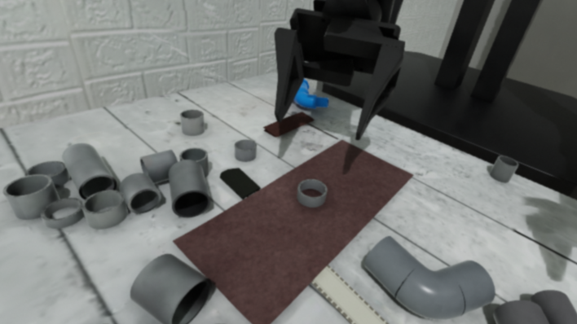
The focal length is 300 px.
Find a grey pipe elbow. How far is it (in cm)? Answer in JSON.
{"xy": [410, 282], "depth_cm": 18.9}
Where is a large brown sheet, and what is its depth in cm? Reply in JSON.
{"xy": [299, 243], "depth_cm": 23.3}
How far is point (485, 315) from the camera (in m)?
0.206
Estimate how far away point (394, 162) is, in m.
0.360
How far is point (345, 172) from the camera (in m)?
0.323
